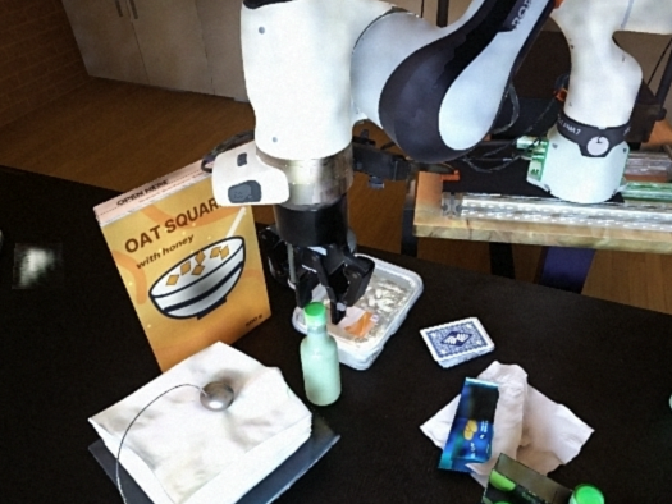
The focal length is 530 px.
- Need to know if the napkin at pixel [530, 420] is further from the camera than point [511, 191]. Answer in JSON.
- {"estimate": false}
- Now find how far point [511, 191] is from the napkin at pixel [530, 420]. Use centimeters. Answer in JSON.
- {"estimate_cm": 44.6}
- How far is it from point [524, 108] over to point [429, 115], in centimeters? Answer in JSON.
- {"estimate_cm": 82.8}
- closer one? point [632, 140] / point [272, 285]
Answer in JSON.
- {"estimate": "point [272, 285]"}
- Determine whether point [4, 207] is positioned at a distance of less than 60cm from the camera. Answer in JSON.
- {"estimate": false}
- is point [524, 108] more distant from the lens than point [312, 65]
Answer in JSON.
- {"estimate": true}
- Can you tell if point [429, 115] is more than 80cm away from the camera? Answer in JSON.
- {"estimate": false}
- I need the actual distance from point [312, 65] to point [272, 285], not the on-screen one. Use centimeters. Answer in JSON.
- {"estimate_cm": 54.4}
